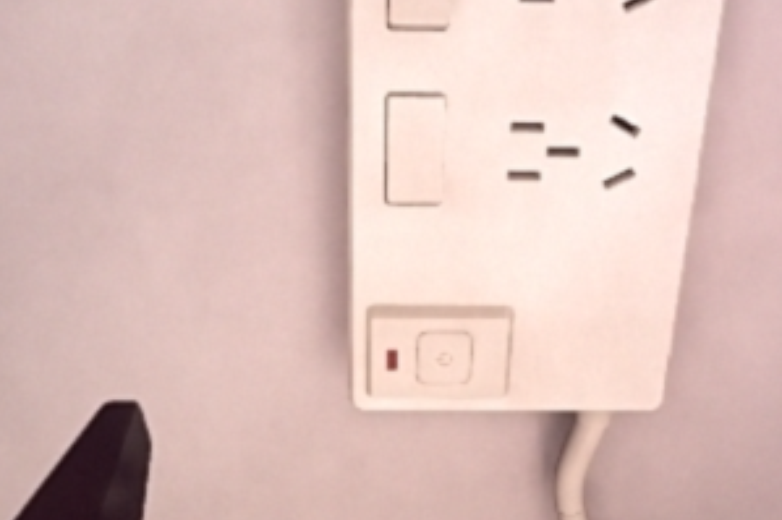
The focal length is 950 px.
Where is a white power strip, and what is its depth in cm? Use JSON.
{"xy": [482, 207], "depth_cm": 23.6}
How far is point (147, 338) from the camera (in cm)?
28.0
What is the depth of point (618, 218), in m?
0.24
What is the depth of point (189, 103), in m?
0.25
